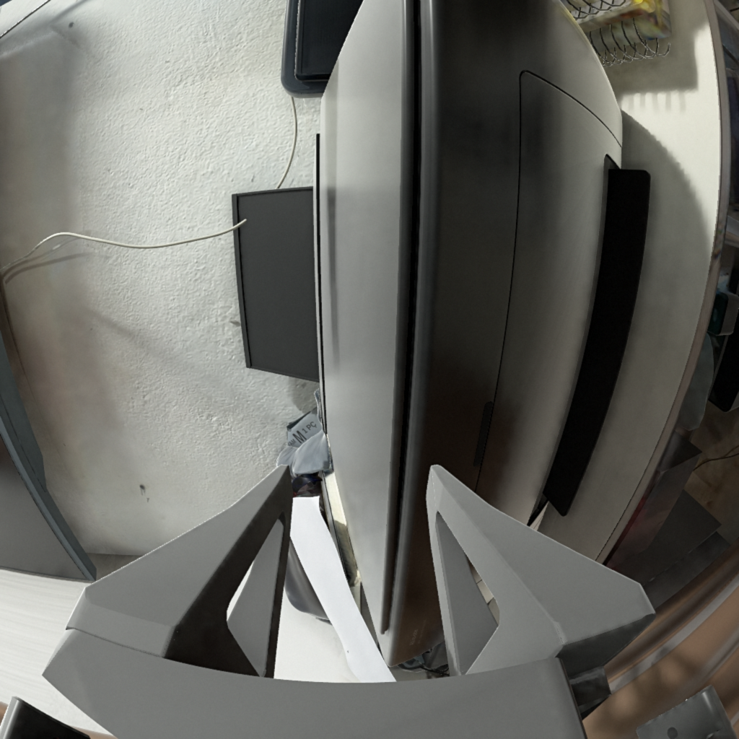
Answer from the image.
- I need to know if the white paper at 322,574 is closer than 60 cm to the camera. Reply YES or NO.
- YES.
- depth from camera for the spiral notebook at 599,36
- 12.1 cm.
- what is distance of the spot at pixel 655,370 to the camera
- 16.2 cm.
- I'm checking: the spot at pixel 251,492 further than 5 cm from the camera? Reply YES or NO.
- YES.
- What distance separates the spiral notebook at 599,36 from the white paper at 322,574?
- 54.1 cm.
- Where along the depth axis is the spot at pixel 633,213, counting from the camera?
- 15.7 cm.
